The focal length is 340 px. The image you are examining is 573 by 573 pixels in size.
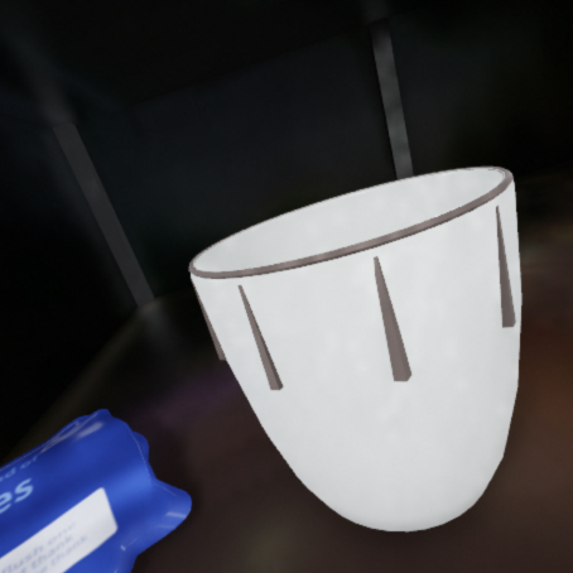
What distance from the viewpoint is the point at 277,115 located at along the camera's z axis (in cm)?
39.6

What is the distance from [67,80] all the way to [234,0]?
0.14m

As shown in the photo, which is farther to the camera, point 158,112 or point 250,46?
point 158,112

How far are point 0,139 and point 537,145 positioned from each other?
579 millimetres

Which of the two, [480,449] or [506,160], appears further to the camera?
[506,160]

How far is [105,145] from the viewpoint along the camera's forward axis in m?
0.38

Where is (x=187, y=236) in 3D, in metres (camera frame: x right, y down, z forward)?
(-0.125, -0.062, 0.420)

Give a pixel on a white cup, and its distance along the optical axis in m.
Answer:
(399, 318), 0.057 m

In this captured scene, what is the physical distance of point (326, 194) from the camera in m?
0.43

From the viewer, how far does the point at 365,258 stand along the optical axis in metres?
0.05

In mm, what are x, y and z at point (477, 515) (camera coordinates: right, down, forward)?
(50, 60, 89)

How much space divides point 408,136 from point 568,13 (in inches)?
8.57

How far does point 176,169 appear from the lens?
398 mm

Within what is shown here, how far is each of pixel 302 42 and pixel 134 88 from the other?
181 millimetres

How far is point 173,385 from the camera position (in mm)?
201

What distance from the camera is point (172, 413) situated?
0.569 feet

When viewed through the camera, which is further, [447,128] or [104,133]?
[447,128]

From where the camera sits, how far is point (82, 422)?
0.14 m
